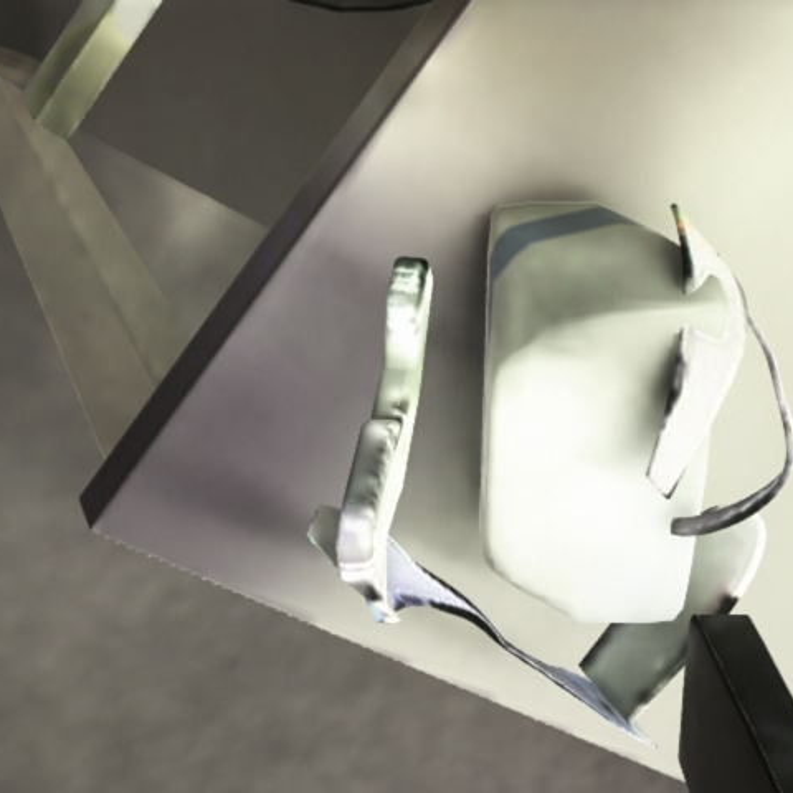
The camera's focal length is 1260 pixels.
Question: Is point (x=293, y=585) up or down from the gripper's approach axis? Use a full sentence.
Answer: To aim directly at point (x=293, y=585), the end effector must shift, in its own frame, down.

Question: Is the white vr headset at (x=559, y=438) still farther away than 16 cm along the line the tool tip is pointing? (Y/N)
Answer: Y

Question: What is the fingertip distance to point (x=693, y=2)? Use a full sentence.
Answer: Measured from the fingertips, point (x=693, y=2) is 40.4 cm away.

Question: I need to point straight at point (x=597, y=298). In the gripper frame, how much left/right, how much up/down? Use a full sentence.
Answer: The sideways and vertical offset from the gripper's axis to point (x=597, y=298) is 8.1 cm right and 3.1 cm down.

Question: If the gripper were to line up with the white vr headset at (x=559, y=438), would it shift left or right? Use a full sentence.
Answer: To grasp the white vr headset at (x=559, y=438), the jaws have to slide right.

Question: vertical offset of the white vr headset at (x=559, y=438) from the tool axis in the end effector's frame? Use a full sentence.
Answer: For the arm to point straight at the white vr headset at (x=559, y=438), its up/down shift in the gripper's own frame is 8.6 cm down.

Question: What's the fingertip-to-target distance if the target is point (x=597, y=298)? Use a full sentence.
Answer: Measured at the fingertips, my distance to point (x=597, y=298) is 29.8 cm.

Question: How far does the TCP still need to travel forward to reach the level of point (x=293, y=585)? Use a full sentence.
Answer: Moving straight along its axis, the tool tip reaches the level of point (x=293, y=585) after 35.0 cm.

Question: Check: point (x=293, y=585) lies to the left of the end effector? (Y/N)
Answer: Y

